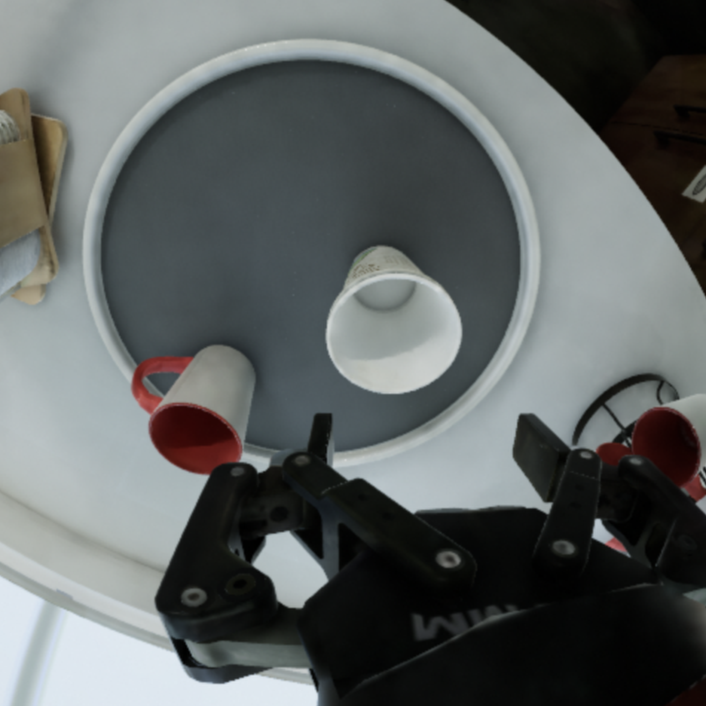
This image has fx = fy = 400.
Any idea how wide the paper cup at (416, 329) is? Spell it out. Nine centimetres
